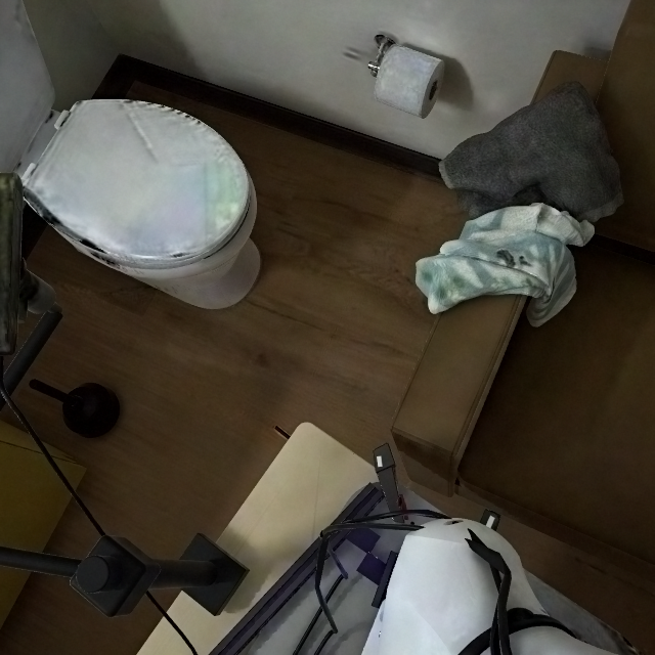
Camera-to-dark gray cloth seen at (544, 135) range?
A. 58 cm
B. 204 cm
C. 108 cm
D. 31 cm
C
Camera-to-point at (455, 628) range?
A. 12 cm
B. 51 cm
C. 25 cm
B
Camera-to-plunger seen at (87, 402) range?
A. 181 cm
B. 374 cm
A
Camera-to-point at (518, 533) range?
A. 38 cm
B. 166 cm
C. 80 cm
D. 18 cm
B
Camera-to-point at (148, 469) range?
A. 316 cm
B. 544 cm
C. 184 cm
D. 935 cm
C
